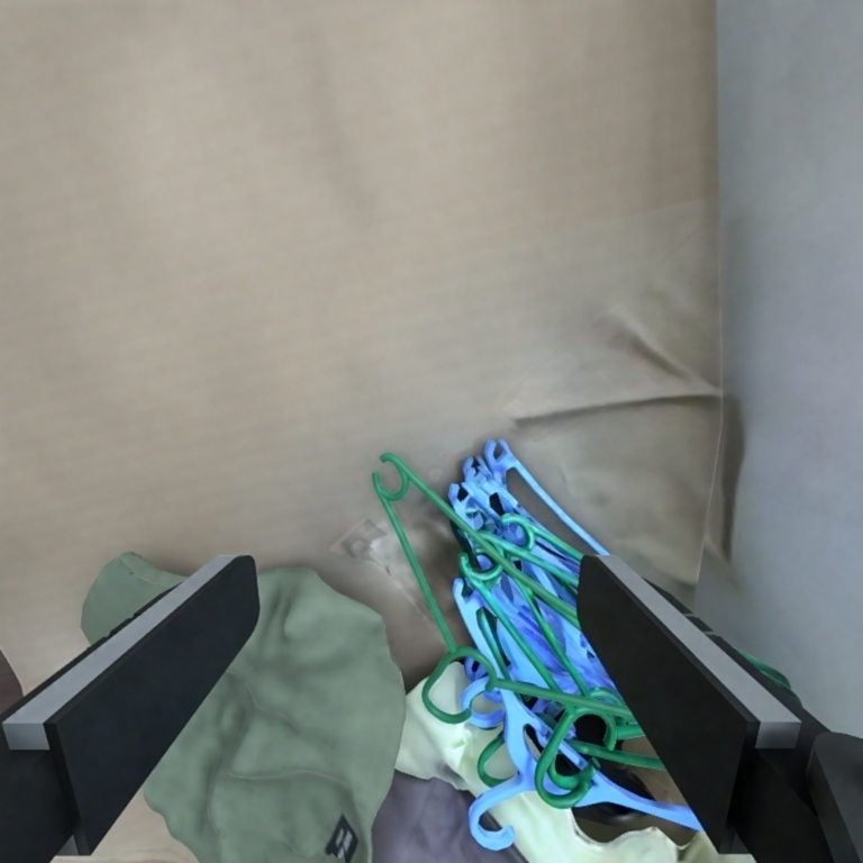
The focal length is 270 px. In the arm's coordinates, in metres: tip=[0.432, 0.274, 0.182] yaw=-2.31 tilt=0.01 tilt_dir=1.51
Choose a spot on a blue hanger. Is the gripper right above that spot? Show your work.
Blue hanger: pixel (515, 741)
Where the gripper would land: (429, 438)
Error right in the image ≈ 0.086 m
Error up in the image ≈ -0.290 m
Image right, in the arm's axes = (cos(yaw), sin(yaw)) = (cos(-2.31), sin(-2.31)) = (-0.674, -0.739)
Image up, in the arm's axes = (-sin(yaw), cos(yaw)) = (0.739, -0.674)
Move = error right × image right + error up × image up = 0.086 × (-0.674, -0.739) + (-0.290) × (0.739, -0.674) = (-0.272, 0.132) m
New position = tip + move = (0.432, 0.274) + (-0.272, 0.132) = (0.160, 0.406) m
Length of the move = √((-0.272)² + 0.132²) = 0.302 m
Lined up (within 0.02 m)? 0.302 ≥ 0.02, so no
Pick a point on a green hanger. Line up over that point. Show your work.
Green hanger: pixel (593, 692)
Where the gripper would land: (429, 438)
Error right in the image ≈ 0.159 m
Error up in the image ≈ -0.237 m
Image right, in the arm's axes = (cos(yaw), sin(yaw)) = (cos(-2.31), sin(-2.31)) = (-0.674, -0.739)
Image up, in the arm's axes = (-sin(yaw), cos(yaw)) = (0.739, -0.674)
Move = error right × image right + error up × image up = 0.159 × (-0.674, -0.739) + (-0.237) × (0.739, -0.674) = (-0.282, 0.042) m
New position = tip + move = (0.432, 0.274) + (-0.282, 0.042) = (0.150, 0.316) m
Length of the move = √((-0.282)² + 0.042²) = 0.285 m
Lined up to begin with (within 0.02 m)? 0.285 ≥ 0.02, so no
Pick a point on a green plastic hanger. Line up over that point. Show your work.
Green plastic hanger: pixel (397, 461)
Where the gripper would land: (429, 438)
Error right in the image ≈ -0.029 m
Error up in the image ≈ -0.014 m
Image right, in the arm's axes = (cos(yaw), sin(yaw)) = (cos(-2.31), sin(-2.31)) = (-0.674, -0.739)
Image up, in the arm's axes = (-sin(yaw), cos(yaw)) = (0.739, -0.674)
Move = error right × image right + error up × image up = -0.029 × (-0.674, -0.739) + (-0.014) × (0.739, -0.674) = (0.009, 0.031) m
New position = tip + move = (0.432, 0.274) + (0.009, 0.031) = (0.441, 0.305) m
Length of the move = √(0.009² + 0.031²) = 0.032 m
Lined up to begin with (within 0.02 m)? 0.032 ≥ 0.02, so no
